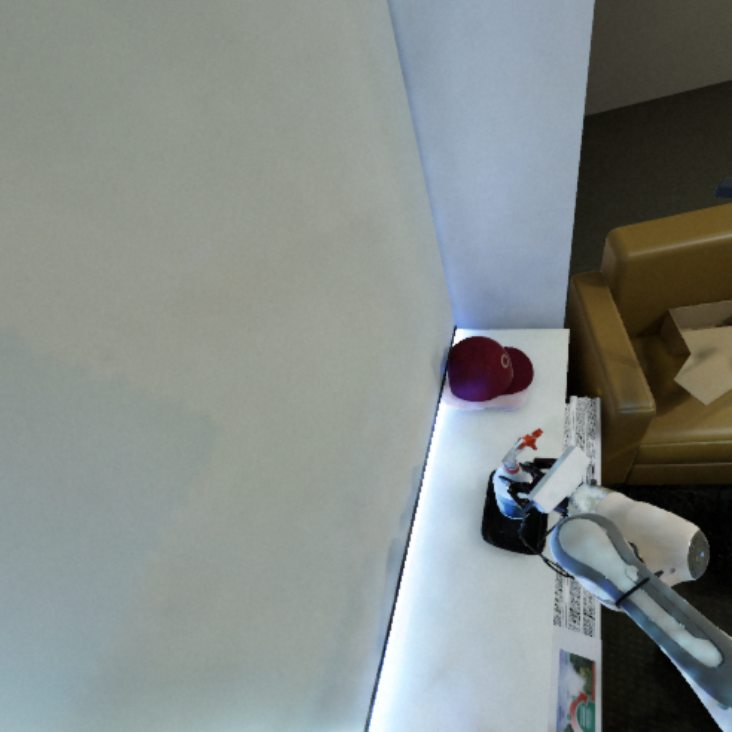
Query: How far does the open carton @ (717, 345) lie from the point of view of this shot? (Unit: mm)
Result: 1475
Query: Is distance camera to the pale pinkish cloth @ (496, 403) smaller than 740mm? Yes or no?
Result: no
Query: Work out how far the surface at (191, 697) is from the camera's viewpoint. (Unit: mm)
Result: 395
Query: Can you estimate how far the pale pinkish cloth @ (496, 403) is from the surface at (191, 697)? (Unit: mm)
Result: 1110
